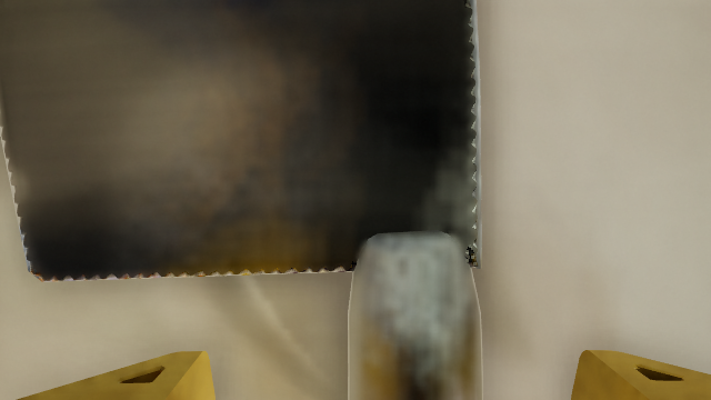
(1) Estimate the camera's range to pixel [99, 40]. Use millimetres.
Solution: Around 87 mm.
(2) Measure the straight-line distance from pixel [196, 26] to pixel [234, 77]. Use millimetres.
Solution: Around 10 mm.
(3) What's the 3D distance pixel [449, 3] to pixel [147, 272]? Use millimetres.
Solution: Around 66 mm.
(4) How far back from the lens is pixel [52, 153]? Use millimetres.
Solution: Around 90 mm.
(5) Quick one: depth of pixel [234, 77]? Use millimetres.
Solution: Around 86 mm.
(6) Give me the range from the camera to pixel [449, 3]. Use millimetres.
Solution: Around 81 mm.
